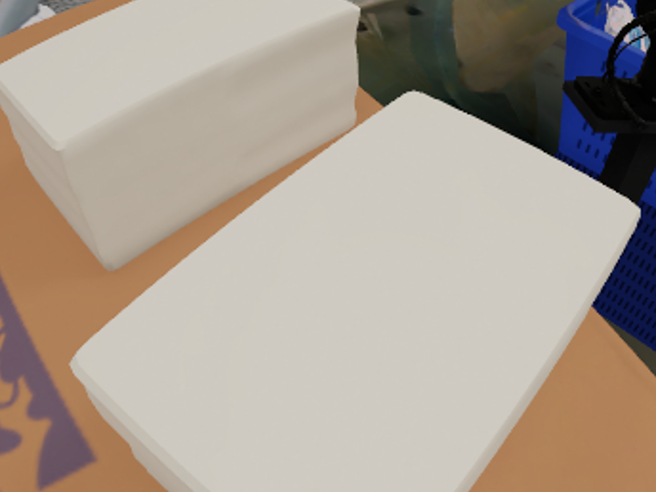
### what depth is the white block at (389, 279) at
A. 5.4 in
B. 1.2 in
C. 2.6 in
A.

### Find the distance between the surface at (140, 287) and the camera.
A. 38.9 in
B. 82.3 in
C. 8.7 in
D. 18.3 in
C.

### How far is the surface at (216, 245) from me, looking through this camera?
A. 8.5 in
B. 2.5 in
C. 3.8 in
D. 5.7 in
D.

